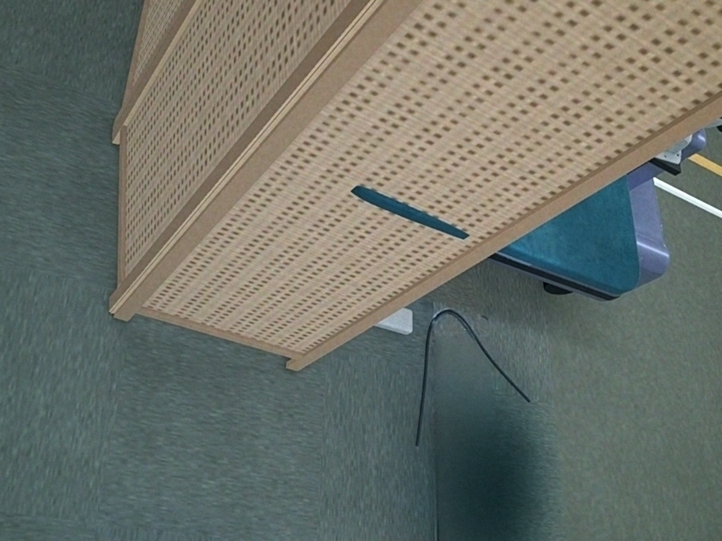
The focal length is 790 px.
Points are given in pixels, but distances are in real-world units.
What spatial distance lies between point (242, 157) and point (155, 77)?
0.600 metres

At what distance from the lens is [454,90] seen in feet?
3.500

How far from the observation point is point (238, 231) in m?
1.420

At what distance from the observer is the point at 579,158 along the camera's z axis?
1169mm

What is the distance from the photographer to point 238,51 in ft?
4.329

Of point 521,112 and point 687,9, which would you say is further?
point 521,112

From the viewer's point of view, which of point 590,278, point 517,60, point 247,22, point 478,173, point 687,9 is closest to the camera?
point 687,9

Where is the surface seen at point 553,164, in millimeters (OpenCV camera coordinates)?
(288, -159, 1187)

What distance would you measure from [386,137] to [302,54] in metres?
0.170

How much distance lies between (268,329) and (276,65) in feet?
2.442

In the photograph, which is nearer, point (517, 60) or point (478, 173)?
point (517, 60)

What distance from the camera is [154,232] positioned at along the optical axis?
5.189ft

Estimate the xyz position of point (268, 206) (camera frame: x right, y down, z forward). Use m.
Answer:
(-0.156, -0.109, 1.342)

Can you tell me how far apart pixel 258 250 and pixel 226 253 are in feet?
0.211

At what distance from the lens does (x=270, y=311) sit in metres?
1.694

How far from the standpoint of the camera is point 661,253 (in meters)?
2.283

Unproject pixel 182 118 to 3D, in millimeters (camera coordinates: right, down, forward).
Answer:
(-342, -292, 1521)

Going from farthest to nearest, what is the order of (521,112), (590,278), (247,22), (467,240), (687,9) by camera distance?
(590,278)
(467,240)
(247,22)
(521,112)
(687,9)

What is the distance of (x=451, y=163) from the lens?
47.42 inches

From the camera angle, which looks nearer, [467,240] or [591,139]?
[591,139]

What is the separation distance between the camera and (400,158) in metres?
1.203

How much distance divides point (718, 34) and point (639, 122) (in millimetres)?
171

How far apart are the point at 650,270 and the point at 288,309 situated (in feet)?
3.848
